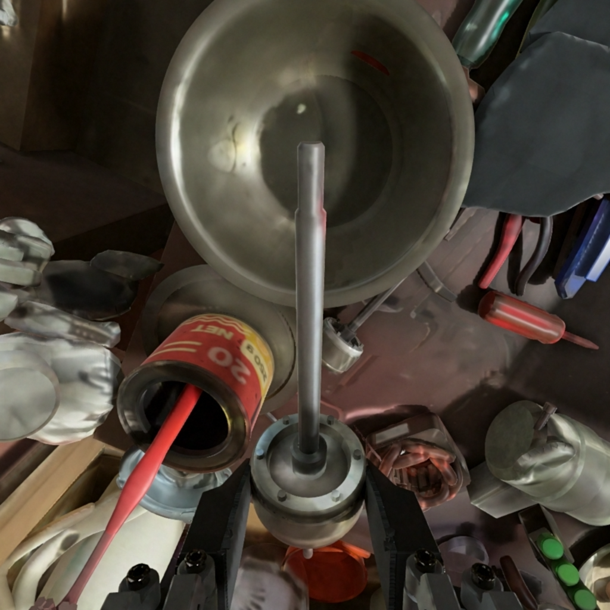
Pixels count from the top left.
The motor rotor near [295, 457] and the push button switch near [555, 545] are 32.9 centimetres apart.
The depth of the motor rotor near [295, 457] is 14.2 centimetres.
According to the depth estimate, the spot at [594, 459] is 29.2 centimetres from the camera.
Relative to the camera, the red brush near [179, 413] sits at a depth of 25.9 centimetres.
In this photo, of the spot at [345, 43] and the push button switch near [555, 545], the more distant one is the push button switch near [555, 545].
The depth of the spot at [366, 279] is 24.7 centimetres.
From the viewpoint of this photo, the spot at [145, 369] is 22.6 centimetres away.
